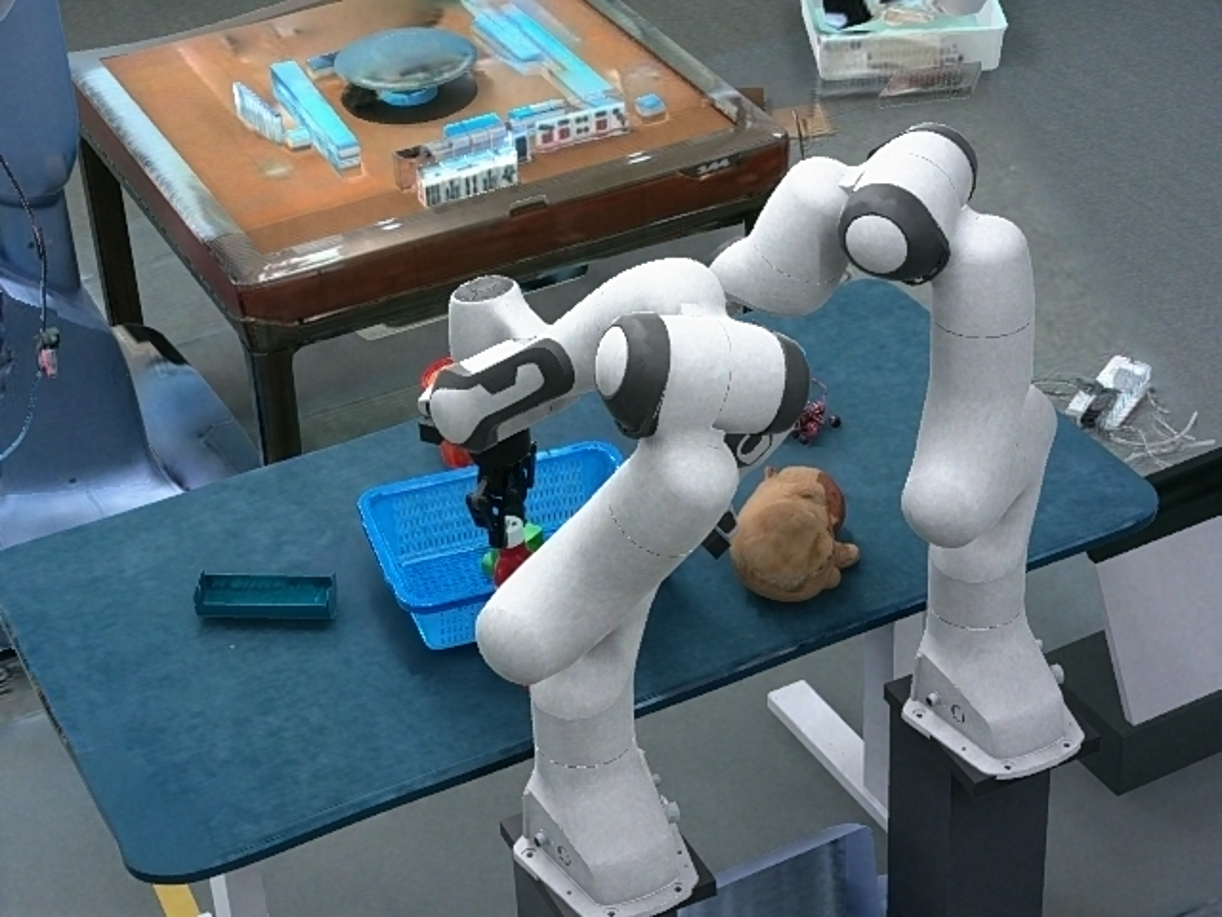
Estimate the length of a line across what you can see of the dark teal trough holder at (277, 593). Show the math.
Physical size: about 18.1 cm
Edges: (194, 593), (337, 595)
Size in pixels = sqrt((337 - 194)^2 + (595 - 593)^2) = 143 px
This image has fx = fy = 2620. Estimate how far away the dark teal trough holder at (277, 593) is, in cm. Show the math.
Depth = focal length * physical size / size in pixels = 2620 * 18.1 / 143 = 331.6 cm
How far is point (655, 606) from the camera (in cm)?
330.2
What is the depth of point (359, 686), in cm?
319.7
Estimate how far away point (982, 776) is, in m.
2.977
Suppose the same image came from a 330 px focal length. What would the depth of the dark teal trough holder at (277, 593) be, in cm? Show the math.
Depth = focal length * physical size / size in pixels = 330 * 18.1 / 143 = 41.8 cm
